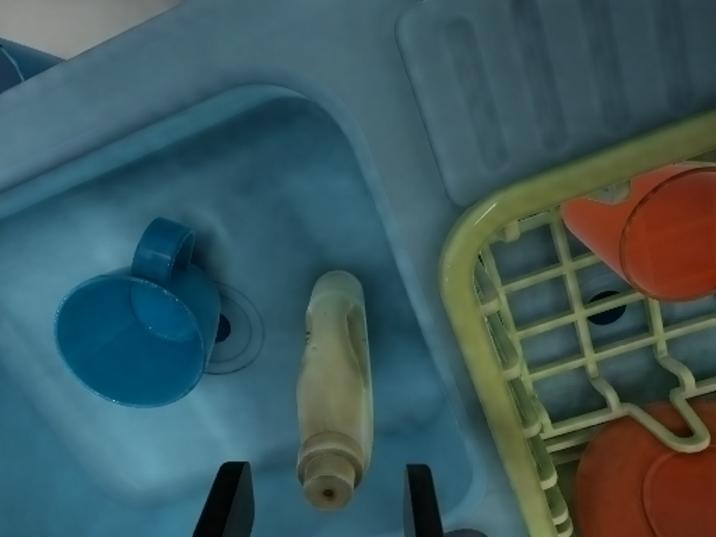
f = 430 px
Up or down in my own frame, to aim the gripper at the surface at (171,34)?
It's up in the gripper's frame.

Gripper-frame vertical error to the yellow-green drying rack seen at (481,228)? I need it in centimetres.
Go 6.9 cm up.

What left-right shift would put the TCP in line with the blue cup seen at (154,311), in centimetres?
Estimate: 8.8 cm to the left.

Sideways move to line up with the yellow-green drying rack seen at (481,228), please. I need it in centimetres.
4.2 cm to the right, approximately.

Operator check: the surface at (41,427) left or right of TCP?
Pretty sure it's left.

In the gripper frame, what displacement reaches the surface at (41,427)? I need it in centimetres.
The fingertips will meet the surface at (41,427) after a gripper-frame move of 14.9 cm to the left, 4.9 cm down and 7.8 cm forward.

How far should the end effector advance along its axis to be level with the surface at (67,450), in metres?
Estimated 0.081 m.

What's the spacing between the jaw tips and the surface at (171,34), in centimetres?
Around 12.6 cm, I'd say.

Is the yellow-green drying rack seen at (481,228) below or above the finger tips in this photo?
In the photo, the yellow-green drying rack seen at (481,228) is above the finger tips.

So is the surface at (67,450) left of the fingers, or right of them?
My answer: left.

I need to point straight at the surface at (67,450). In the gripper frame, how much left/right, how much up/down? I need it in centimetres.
Move the gripper 14.2 cm to the left and 6.7 cm down.

